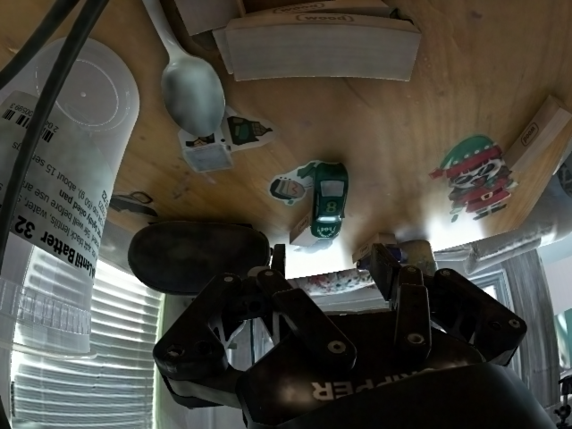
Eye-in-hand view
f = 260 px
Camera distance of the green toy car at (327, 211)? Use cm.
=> Maybe 19.6 centimeters.
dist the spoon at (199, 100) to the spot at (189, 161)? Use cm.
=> I get 6.5 centimeters.
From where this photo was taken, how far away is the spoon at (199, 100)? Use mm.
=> The camera is 129 millimeters from the spoon at (199, 100).
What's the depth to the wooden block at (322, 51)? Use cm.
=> 8.6 centimeters or so.
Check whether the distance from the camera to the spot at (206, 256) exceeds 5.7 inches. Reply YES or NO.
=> YES.
